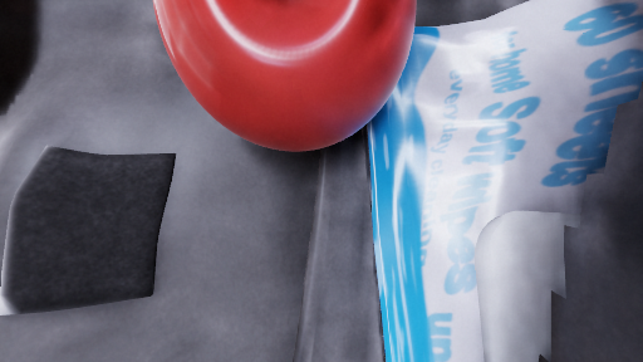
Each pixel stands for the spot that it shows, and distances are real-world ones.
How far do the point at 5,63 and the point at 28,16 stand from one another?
24mm

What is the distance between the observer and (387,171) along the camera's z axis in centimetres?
10.1

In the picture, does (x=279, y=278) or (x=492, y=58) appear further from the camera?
(x=279, y=278)

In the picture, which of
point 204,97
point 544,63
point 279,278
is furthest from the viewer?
point 279,278

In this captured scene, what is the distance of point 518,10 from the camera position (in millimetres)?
86

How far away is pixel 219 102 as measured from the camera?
0.056m

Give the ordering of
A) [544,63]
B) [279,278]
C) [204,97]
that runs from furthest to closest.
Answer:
[279,278], [544,63], [204,97]

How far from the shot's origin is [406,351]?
0.085m

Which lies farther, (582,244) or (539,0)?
(539,0)

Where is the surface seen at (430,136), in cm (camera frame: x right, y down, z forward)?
(5.0, -2.0, 9.9)

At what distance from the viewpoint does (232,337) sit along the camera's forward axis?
106 mm

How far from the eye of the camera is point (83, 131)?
9.0 centimetres

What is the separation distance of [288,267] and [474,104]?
11.5 centimetres

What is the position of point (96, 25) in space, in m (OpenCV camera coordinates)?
(-0.108, -0.075, 0.104)

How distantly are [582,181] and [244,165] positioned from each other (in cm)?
13.0

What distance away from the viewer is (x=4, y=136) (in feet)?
0.265

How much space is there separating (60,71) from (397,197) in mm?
160

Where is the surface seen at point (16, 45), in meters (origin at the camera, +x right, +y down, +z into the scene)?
(-0.132, -0.059, 0.094)

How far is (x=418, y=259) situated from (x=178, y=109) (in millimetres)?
127

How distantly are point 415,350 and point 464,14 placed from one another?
15.6 cm

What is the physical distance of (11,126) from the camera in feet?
0.272

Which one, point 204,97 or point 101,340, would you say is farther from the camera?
point 101,340

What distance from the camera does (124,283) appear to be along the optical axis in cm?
8.8
